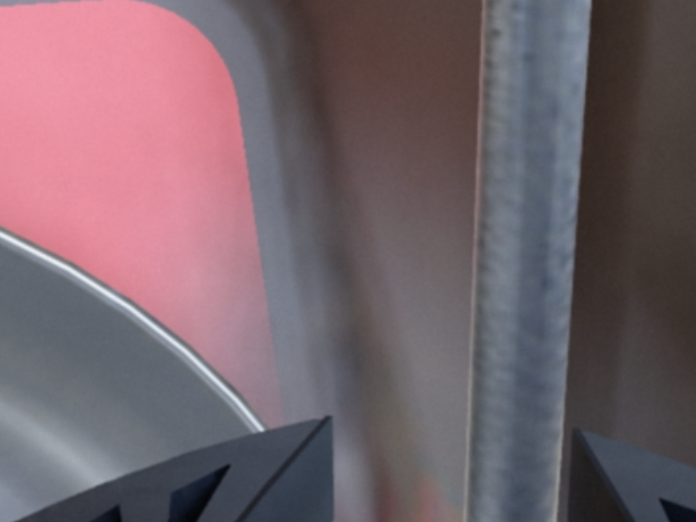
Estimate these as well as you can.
depth check: pixel x=413, y=298 beyond the metal utensil located at x=533, y=5? Yes or no?
=> Yes
Estimate depth: pixel x=674, y=179.
=> Around 15.6 cm
Camera distance of pixel x=665, y=459?
=> Around 10.8 cm
farther from camera: pixel x=79, y=302 than pixel x=356, y=484? Yes or no?
=> No
Would pixel x=612, y=170 be more than 30 cm from the camera in this shot? Yes or no?
=> No
Based on this photo, what's the distance between pixel x=79, y=302 and the metal utensil located at x=533, y=5?
=> Around 10.4 cm
the depth at pixel x=48, y=483?
=> Around 23.9 cm
